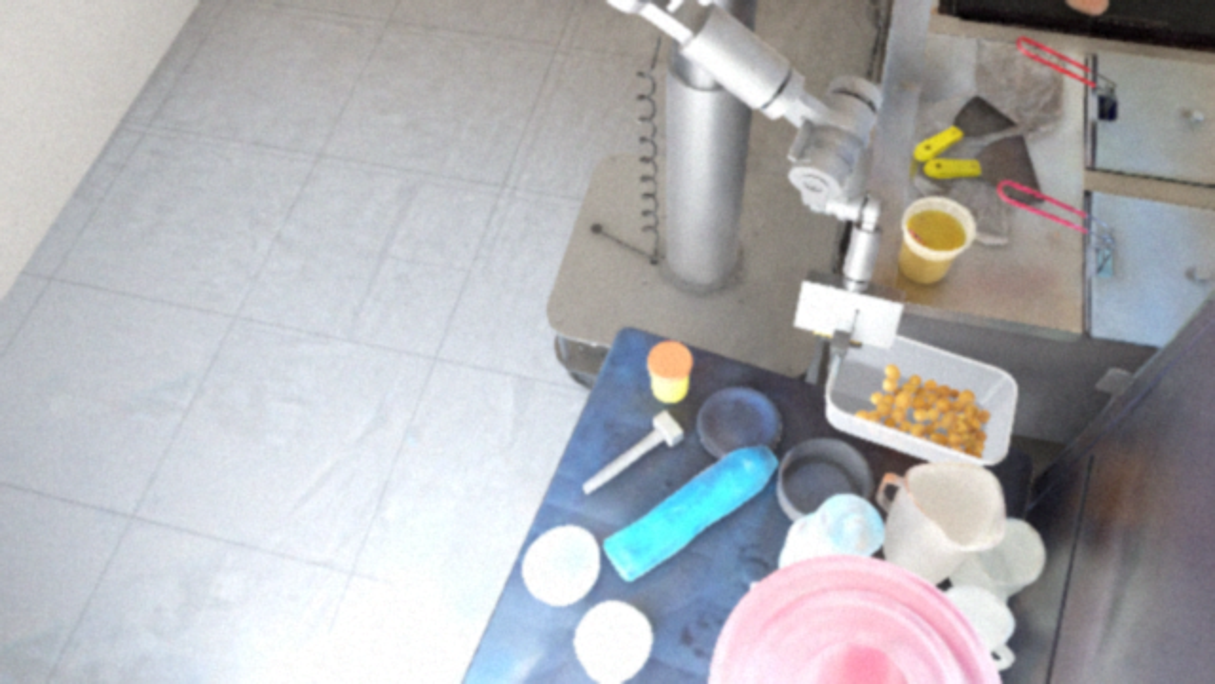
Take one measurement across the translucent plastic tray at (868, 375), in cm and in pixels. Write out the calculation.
Real span ≈ 17.6 cm
Opposite edges: (906, 452), (939, 349)
Span in the image = √((939 − 906)² + (452 − 349)²) = 108 px
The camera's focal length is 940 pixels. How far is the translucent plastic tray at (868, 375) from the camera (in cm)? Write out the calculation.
Depth = focal length × real span / span in the image = 940 × 17.6 / 108 = 153.2 cm
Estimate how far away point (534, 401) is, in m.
2.454
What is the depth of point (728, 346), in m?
2.035
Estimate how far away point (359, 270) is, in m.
2.691
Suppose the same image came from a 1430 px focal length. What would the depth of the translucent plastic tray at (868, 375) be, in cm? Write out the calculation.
Depth = focal length × real span / span in the image = 1430 × 17.6 / 108 = 233.0 cm
